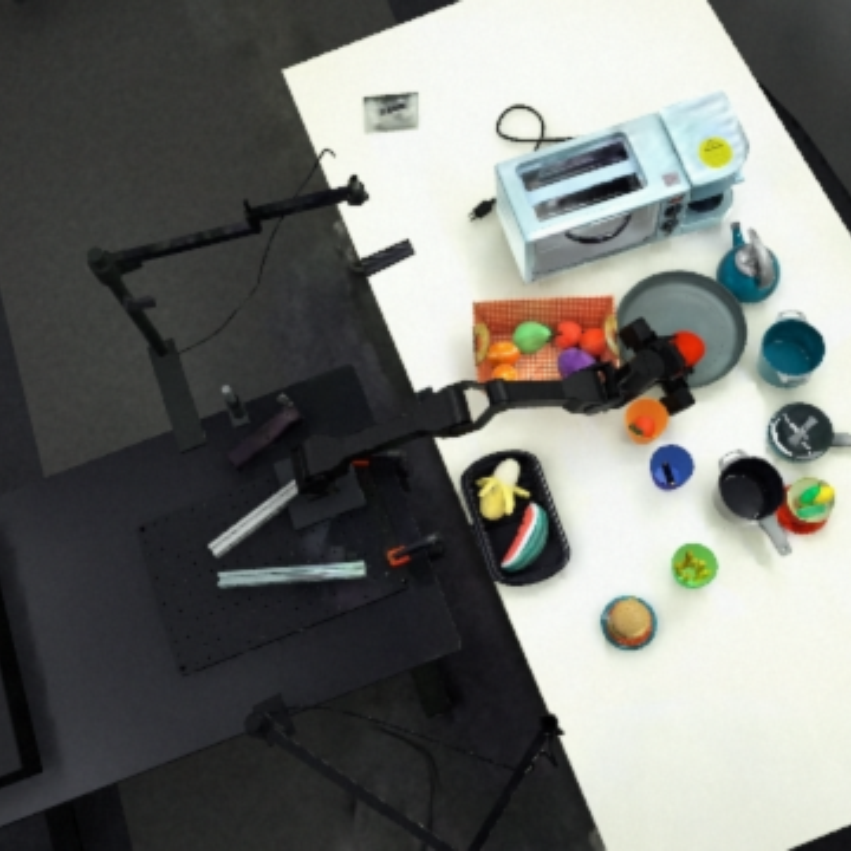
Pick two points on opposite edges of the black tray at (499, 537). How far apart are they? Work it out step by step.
Physical size ≈ 25.7 cm
Edges: (493, 454), (536, 583)
Size in the image = √((536 − 493)² + (583 − 454)²) = 136 px
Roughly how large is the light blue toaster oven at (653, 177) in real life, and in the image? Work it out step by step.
Physical size ≈ 47.3 cm
Edges: (503, 228), (749, 146)
Size in the image = √((749 − 503)² + (228 − 146)²) = 259 px
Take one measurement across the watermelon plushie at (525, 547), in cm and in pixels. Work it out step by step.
Physical size ≈ 12.6 cm
Edges: (515, 571), (543, 509)
Size in the image = √((543 − 515)² + (571 − 509)²) = 68 px
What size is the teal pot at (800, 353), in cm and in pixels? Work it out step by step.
Physical size ≈ 13.3 cm
Edges: (768, 384), (809, 323)
Size in the image = √((809 − 768)² + (384 − 323)²) = 73 px
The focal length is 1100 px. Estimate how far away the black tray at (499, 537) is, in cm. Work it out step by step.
Distance from the camera = focal length × physical size ÷ size in the image = 1100 × 25.7 ÷ 136 = 207.9 cm
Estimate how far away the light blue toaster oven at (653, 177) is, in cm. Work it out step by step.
Distance from the camera = focal length × physical size ÷ size in the image = 1100 × 47.3 ÷ 259 = 200.9 cm
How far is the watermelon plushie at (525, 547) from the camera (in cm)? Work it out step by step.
Distance from the camera = focal length × physical size ÷ size in the image = 1100 × 12.6 ÷ 68 = 203.8 cm
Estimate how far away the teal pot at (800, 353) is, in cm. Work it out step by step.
Distance from the camera = focal length × physical size ÷ size in the image = 1100 × 13.3 ÷ 73 = 200.4 cm
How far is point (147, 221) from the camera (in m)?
3.295
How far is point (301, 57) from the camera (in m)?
3.431
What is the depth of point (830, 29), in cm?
276.8
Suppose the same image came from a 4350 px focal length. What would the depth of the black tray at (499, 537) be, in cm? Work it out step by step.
Distance from the camera = focal length × physical size ÷ size in the image = 4350 × 25.7 ÷ 136 = 822.0 cm
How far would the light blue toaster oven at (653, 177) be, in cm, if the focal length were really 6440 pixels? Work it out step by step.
Distance from the camera = focal length × physical size ÷ size in the image = 6440 × 47.3 ÷ 259 = 1176.1 cm
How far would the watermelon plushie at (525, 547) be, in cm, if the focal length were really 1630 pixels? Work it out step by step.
Distance from the camera = focal length × physical size ÷ size in the image = 1630 × 12.6 ÷ 68 = 302.0 cm
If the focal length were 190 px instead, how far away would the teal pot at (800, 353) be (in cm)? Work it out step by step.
Distance from the camera = focal length × physical size ÷ size in the image = 190 × 13.3 ÷ 73 = 34.6 cm
